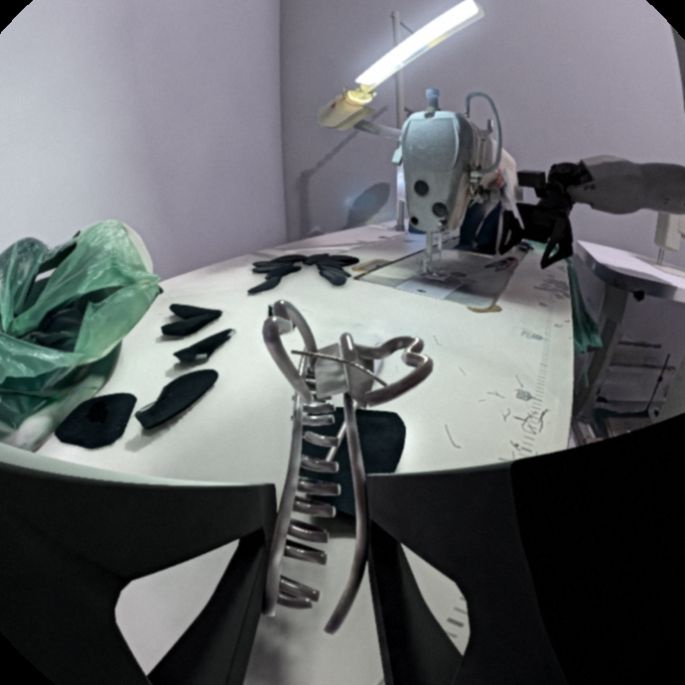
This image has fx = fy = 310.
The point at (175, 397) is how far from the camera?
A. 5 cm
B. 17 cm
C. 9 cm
B
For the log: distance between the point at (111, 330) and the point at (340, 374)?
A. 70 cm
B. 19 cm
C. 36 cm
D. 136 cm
B
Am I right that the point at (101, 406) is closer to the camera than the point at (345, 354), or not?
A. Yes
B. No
B
